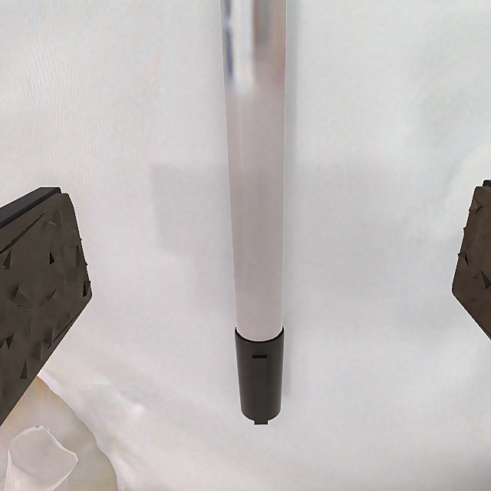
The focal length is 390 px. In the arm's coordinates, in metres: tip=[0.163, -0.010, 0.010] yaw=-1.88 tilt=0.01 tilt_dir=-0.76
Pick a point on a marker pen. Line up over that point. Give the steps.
Marker pen: pixel (258, 317)
Going straight down, the gripper lands at: (267, 211)
Gap right in the picture: about -0.003 m
Gap up in the picture: about -0.033 m
Picture right, in the arm's axes = (cos(yaw), sin(yaw)) = (cos(-1.88), sin(-1.88)) = (-0.304, -0.953)
Picture up, in the arm's axes = (-sin(yaw), cos(yaw)) = (0.953, -0.304)
Move = gap right * picture right + gap up * picture up = -0.003 * (-0.304, -0.953) + (-0.033) * (0.953, -0.304) = (-0.031, 0.013) m
New position = tip + move = (0.163, -0.010) + (-0.031, 0.013) = (0.132, 0.003) m
Distance to move = sqrt((-0.031)^2 + 0.013^2) = 0.034 m
Already lined up (within 0.02 m)? 0.034 >= 0.02, so no
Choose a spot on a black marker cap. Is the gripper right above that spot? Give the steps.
Black marker cap: pixel (262, 408)
Going straight down, the gripper lands at: (267, 211)
Gap right in the picture: about -0.003 m
Gap up in the picture: about -0.067 m
Picture right, in the arm's axes = (cos(yaw), sin(yaw)) = (cos(-1.88), sin(-1.88)) = (-0.304, -0.953)
Picture up, in the arm's axes = (-sin(yaw), cos(yaw)) = (0.953, -0.304)
Move = gap right * picture right + gap up * picture up = -0.003 * (-0.304, -0.953) + (-0.067) * (0.953, -0.304) = (-0.063, 0.023) m
New position = tip + move = (0.163, -0.010) + (-0.063, 0.023) = (0.100, 0.013) m
Distance to move = sqrt((-0.063)^2 + 0.023^2) = 0.067 m
Lined up (within 0.02 m)? 0.067 >= 0.02, so no
